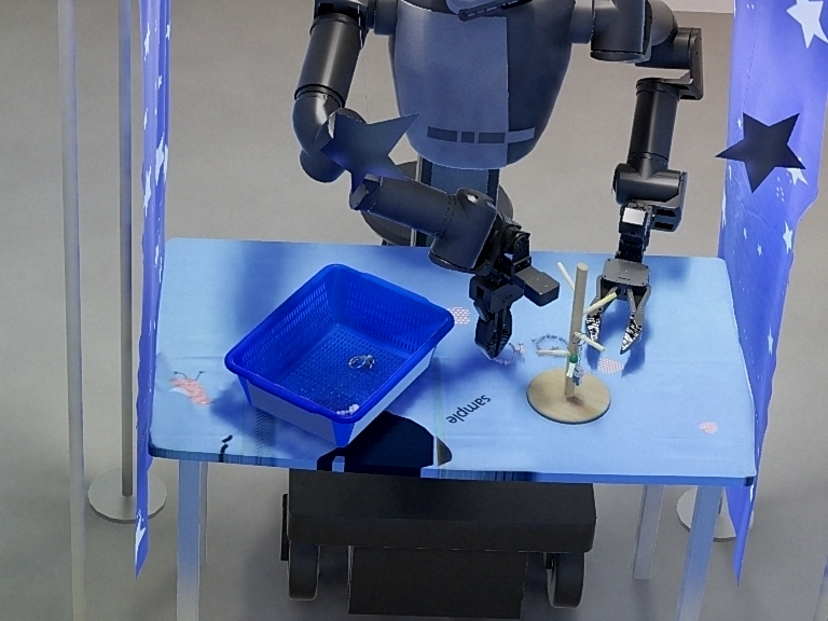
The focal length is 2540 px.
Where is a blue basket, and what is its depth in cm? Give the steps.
Position in the image: (318, 352)
Opposite edges: (290, 296), (392, 401)
Apparent span = √((392 - 290)² + (401 - 296)²) = 146 px
Real span ≈ 25.8 cm
Depth = focal length · real span / apparent span = 2540 · 25.8 / 146 = 448.8 cm
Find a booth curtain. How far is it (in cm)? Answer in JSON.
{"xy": [155, 23], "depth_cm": 383.8}
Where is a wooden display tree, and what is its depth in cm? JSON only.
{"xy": [587, 401], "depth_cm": 428.9}
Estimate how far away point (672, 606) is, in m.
4.987
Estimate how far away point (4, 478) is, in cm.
515.9
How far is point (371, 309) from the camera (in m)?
4.375
